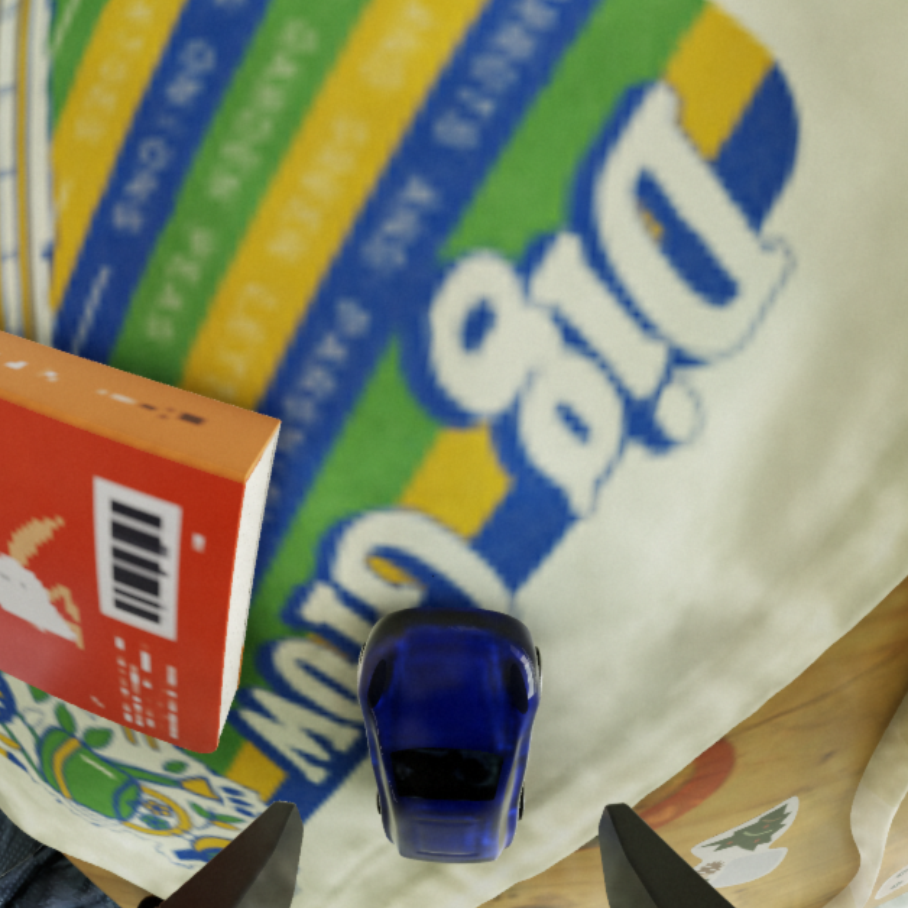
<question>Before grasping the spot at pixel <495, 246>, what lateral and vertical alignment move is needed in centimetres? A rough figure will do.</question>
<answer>1 cm to the right, then 10 cm up.</answer>
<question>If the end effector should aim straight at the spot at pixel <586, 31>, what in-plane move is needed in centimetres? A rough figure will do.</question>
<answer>2 cm to the right, then 13 cm up.</answer>
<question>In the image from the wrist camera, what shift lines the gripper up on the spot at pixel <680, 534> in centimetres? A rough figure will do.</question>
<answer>4 cm to the right, then 5 cm up.</answer>
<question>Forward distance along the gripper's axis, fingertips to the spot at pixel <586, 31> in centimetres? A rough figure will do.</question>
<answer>2 cm.</answer>
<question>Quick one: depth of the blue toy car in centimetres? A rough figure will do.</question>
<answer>9 cm.</answer>
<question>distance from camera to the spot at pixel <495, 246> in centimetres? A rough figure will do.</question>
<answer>8 cm.</answer>
